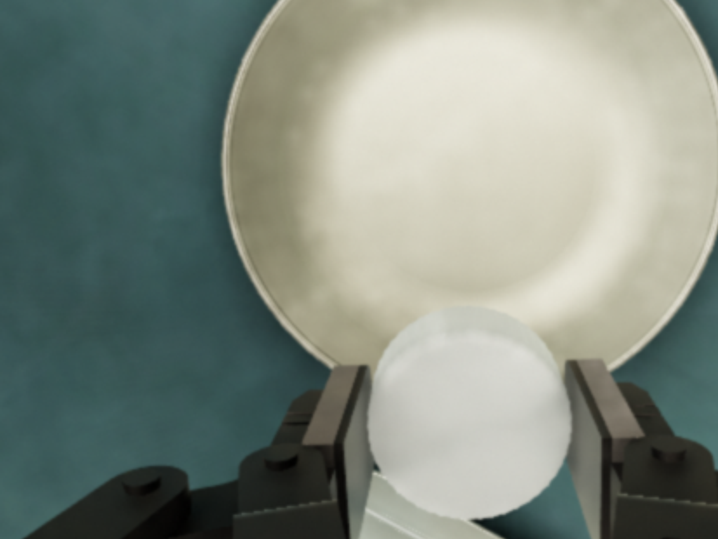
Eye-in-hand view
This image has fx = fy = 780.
distance from camera to point column 475, row 437 (mm) = 146
point column 214, row 80 depth (mm) = 218
depth of point column 652, row 113 (mm) = 201
